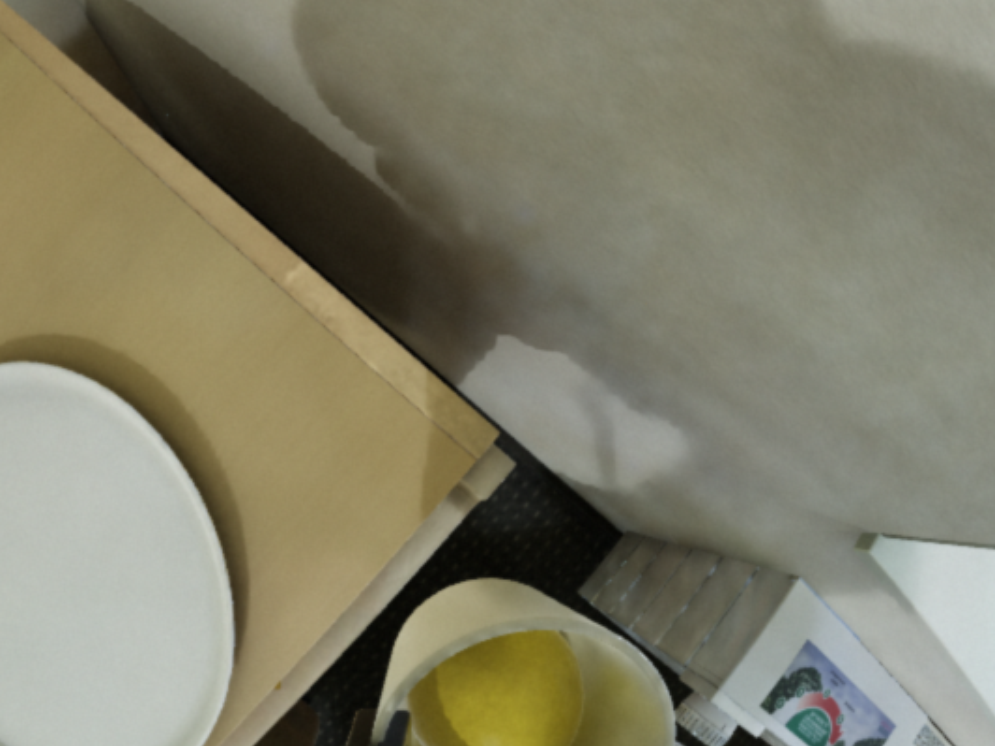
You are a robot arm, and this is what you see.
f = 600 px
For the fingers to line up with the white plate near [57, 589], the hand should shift 201 mm left.
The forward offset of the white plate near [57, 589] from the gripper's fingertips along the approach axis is 111 mm.
